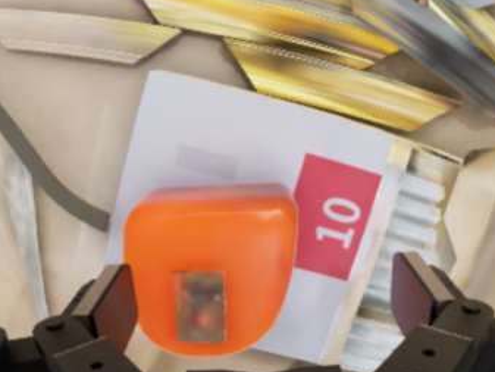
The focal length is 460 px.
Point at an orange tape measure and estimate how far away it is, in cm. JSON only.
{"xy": [188, 250], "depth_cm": 17.5}
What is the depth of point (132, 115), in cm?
22.1
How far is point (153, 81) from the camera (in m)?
0.19
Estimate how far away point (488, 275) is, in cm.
22.4
